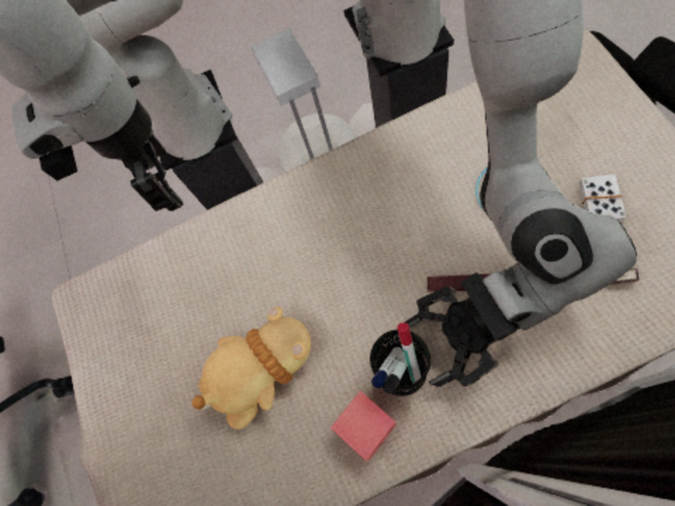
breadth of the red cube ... 0.074 m
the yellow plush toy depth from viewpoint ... 0.771 m
